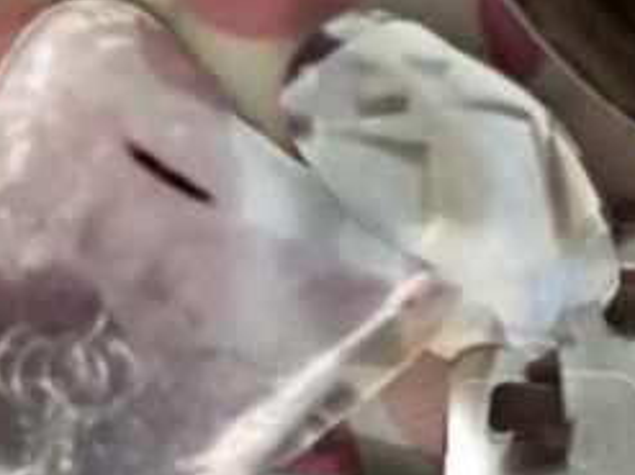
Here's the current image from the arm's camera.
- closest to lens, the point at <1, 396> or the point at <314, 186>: The point at <314, 186>.
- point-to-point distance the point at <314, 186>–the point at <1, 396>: 10 centimeters.
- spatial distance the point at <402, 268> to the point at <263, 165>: 4 centimeters.
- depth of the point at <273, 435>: 18 centimeters.
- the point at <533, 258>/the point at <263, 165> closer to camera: The point at <533, 258>.
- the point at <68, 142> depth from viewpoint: 18 centimeters.
